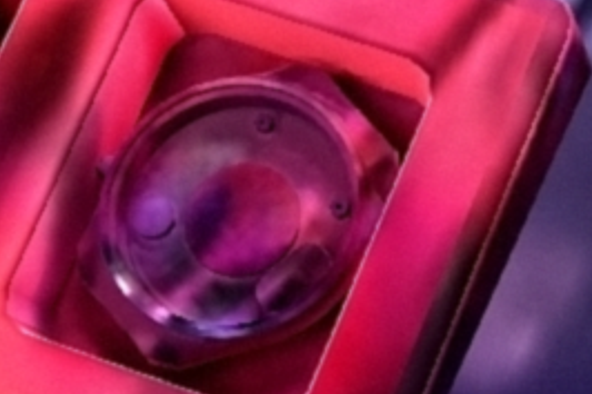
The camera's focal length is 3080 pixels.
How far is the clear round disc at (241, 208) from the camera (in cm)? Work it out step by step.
Real span: about 5.4 cm
Opposite edges: (115, 322), (355, 106)
Apparent span = sqrt((355 - 115)^2 + (322 - 106)^2) = 323 px
Distance = focal length * real span / apparent span = 3080 * 5.4 / 323 = 51.5 cm
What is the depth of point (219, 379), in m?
0.52
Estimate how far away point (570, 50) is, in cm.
51.6
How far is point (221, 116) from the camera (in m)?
0.53
